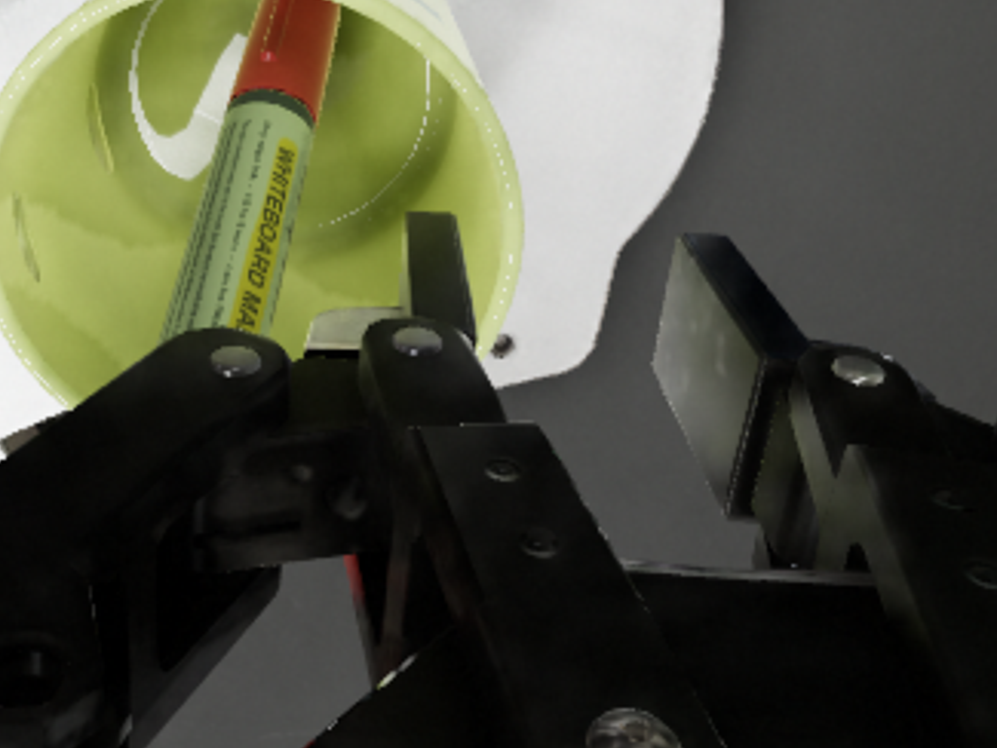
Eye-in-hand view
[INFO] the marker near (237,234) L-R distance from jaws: 4.8 cm to the left.
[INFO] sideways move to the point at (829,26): 8.5 cm to the right.
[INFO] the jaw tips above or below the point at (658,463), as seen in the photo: Above.
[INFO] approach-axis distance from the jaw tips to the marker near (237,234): 3.4 cm.
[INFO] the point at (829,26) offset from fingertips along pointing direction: 13.3 cm.
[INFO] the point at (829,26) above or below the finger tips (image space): Above.
